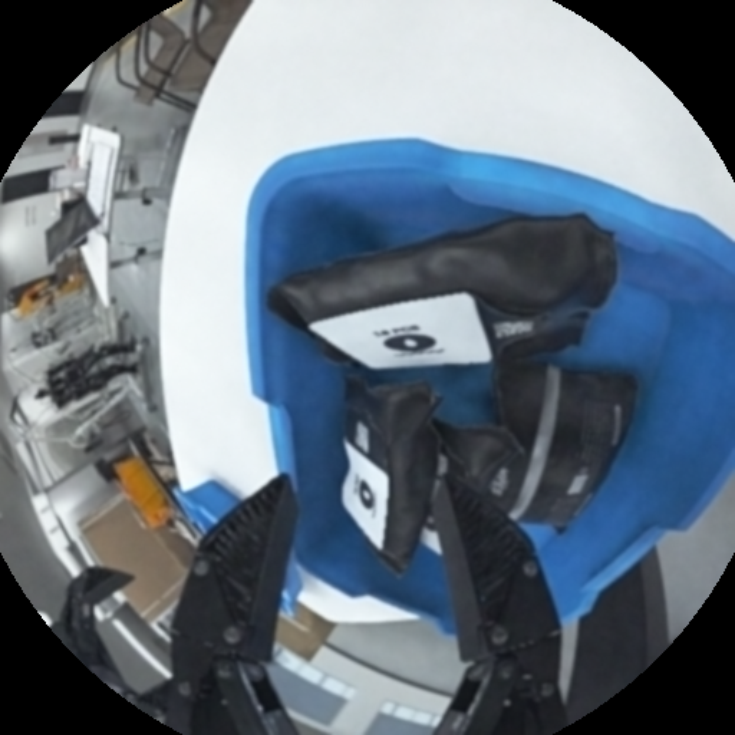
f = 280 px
What two moves in the plane normal to the approach direction would put the TCP in line with the spot at pixel (406, 553) (inches)? Answer in a sentence. The sideways and vertical offset from the gripper's axis to the spot at pixel (406, 553) is 1.1 inches to the right and 3.6 inches down.
Does the end effector need a leftward or rightward shift to align with the black package at (411, 458)? Answer in a sentence. To grasp the black package at (411, 458), the jaws have to slide right.
Operator check: the spot at pixel (204, 396) left or right of TCP? Answer in a sentence. From the hand's current position, the spot at pixel (204, 396) is to the left.
in my own camera frame should I move up or down so I'm pointing straight at the spot at pixel (673, 316)
Answer in a sentence. In the camera picture, the jaws need to travel toward the spot at pixel (673, 316) by going up.
